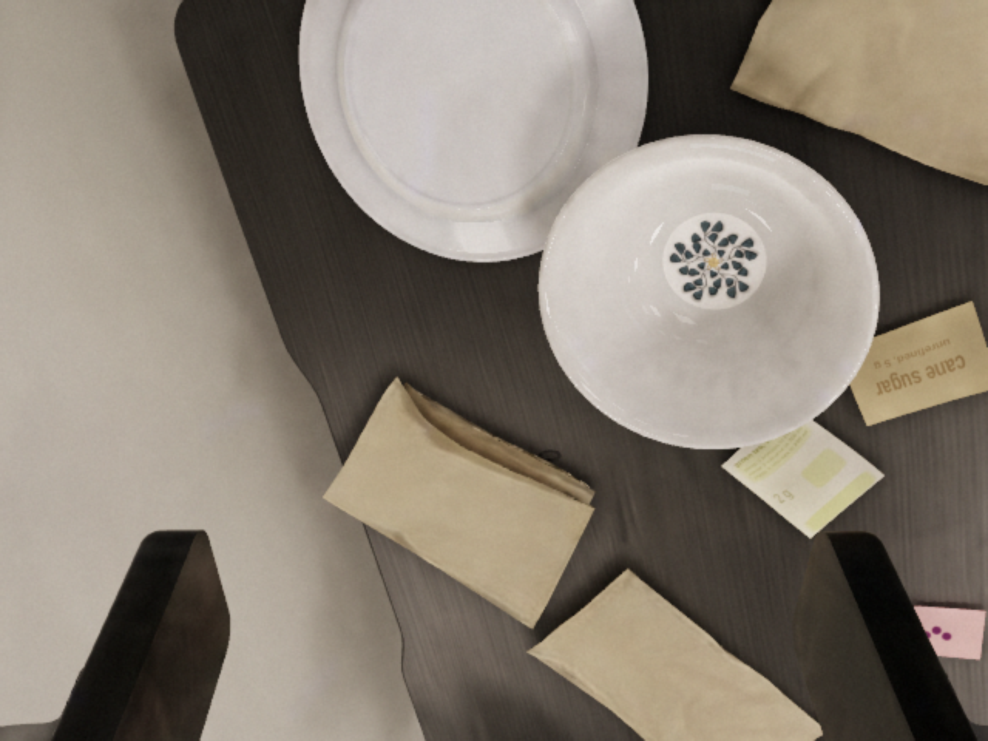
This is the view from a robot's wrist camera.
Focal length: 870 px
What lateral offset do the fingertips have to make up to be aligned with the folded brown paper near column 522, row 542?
1.6 centimeters right
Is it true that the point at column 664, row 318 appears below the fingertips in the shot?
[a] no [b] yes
[a]
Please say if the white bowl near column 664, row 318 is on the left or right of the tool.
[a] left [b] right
[b]
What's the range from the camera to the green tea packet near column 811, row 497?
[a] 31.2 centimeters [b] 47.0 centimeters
[b]
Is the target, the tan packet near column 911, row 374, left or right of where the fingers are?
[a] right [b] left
[a]
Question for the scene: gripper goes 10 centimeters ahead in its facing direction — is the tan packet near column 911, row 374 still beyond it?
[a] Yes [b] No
[a]
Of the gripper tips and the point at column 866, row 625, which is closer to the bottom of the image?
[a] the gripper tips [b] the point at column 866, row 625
[b]
